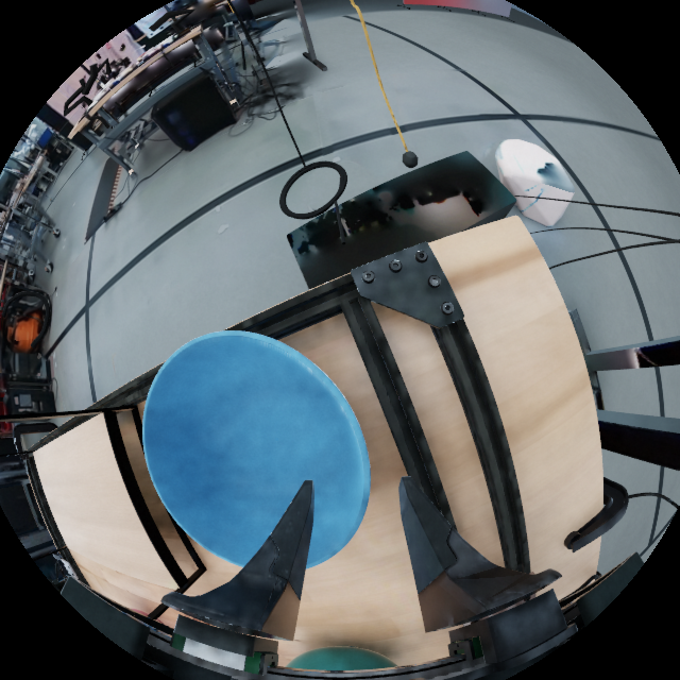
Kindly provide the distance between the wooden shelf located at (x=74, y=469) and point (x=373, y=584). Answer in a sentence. The distance is about 37.0cm.
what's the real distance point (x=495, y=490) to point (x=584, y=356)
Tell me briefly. Roughly 118.2cm in a straight line.
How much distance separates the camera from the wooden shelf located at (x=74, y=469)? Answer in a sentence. It's about 17.5cm away.
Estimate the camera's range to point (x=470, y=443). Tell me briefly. 16.9cm, roughly.
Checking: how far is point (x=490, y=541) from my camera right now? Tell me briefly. Somewhere near 15.2cm.
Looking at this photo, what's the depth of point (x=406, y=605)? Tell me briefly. 15.1cm or so.
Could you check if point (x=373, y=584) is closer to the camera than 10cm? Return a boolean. false
